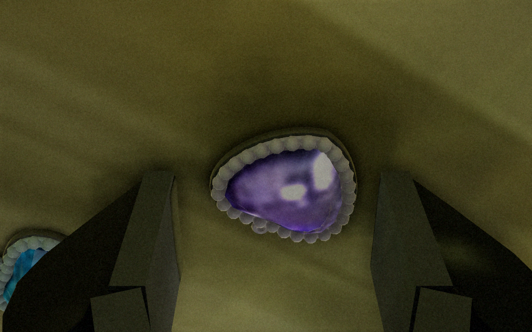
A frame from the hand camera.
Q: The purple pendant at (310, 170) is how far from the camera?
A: 13.2 cm
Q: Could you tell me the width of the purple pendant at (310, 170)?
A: 3.3 cm
